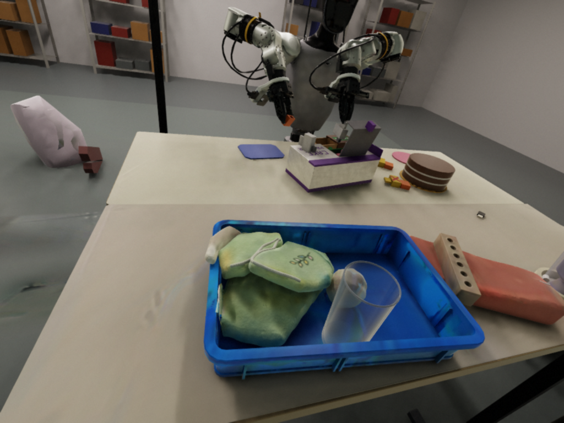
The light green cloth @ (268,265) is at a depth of 366mm.
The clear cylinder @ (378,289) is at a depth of 355mm.
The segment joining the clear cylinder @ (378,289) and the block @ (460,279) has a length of 181mm.
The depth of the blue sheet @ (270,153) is 882mm.
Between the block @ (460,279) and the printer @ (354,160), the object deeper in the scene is the printer.
